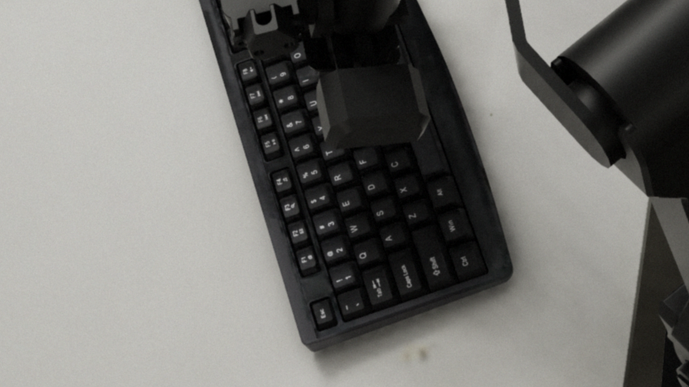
### Guess how far the surface at (302, 316) is from the lens.
1: 2071 mm
2: 644 mm
3: 951 mm
4: 1403 mm
3

### Guess how far the surface at (9, 243) is from the lens.
1: 1043 mm
2: 530 mm
3: 2054 mm
1

### Guess how far the surface at (499, 264) is from the lens.
1: 1826 mm
2: 3537 mm
3: 6850 mm
4: 943 mm
4

### Guess how far the surface at (445, 69) is from the lens.
1: 999 mm
2: 1684 mm
3: 2839 mm
1

### Guess how far the surface at (650, 183) is from the lens.
1: 260 mm
2: 572 mm
3: 2766 mm
4: 1258 mm
2

